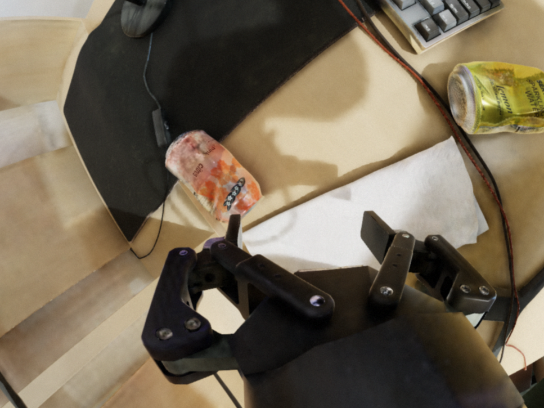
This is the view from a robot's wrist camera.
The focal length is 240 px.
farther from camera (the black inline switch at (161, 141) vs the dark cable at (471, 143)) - the black inline switch
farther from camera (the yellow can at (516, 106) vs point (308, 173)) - point (308, 173)
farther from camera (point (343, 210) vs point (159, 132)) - point (159, 132)
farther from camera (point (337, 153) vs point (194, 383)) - point (194, 383)
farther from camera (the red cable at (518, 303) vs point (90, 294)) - point (90, 294)
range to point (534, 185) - 162 millimeters
